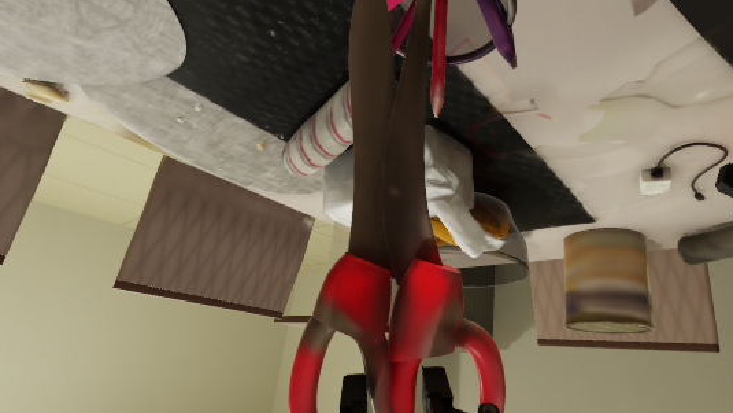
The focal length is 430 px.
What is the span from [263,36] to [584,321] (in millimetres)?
727

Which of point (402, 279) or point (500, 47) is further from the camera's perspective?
point (500, 47)

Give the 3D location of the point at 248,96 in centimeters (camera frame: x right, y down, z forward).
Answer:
(-14.5, -13.6, 56.5)

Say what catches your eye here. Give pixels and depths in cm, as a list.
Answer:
- red handled scissors (395, 150): 15.3 cm
- grey placemat (226, 136): 67.7 cm
- striped roll (315, 143): 54.3 cm

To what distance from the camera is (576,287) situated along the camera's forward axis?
0.813 meters

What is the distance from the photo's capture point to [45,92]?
0.604m

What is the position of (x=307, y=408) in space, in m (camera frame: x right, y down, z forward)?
(-0.022, 0.077, 0.160)

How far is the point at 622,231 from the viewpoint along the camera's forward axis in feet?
2.615

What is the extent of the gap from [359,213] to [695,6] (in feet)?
1.215

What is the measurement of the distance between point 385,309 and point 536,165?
1.750 feet

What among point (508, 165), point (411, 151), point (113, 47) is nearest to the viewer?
point (411, 151)

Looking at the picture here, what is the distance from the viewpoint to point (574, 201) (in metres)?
0.710

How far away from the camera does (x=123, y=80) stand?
1.871ft

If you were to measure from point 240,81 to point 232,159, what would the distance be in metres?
0.237

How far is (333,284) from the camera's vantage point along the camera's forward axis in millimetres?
153

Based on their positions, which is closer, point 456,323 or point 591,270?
point 456,323

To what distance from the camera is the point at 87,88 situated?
23.94 inches

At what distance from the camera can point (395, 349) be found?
6.17 inches
